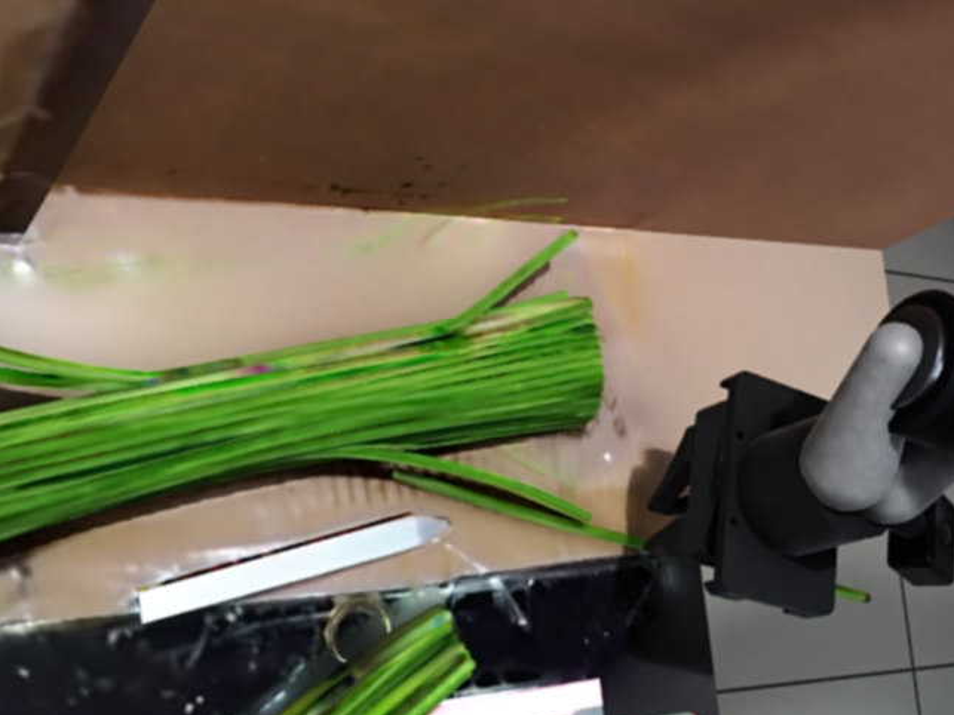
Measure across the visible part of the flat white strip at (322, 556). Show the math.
Actual size ~ 14.2 cm
Edges: (139, 609), (442, 523)
Apparent size = sqrt((442 - 139)**2 + (609 - 523)**2) = 315 px
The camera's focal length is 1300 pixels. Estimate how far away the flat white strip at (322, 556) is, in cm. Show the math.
Distance = focal length * actual size / apparent size = 1300 * 14.2 / 315 = 58.6 cm
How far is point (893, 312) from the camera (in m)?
0.51
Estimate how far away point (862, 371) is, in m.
0.50
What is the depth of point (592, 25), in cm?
48.1
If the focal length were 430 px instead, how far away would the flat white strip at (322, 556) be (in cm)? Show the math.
Distance = focal length * actual size / apparent size = 430 * 14.2 / 315 = 19.4 cm
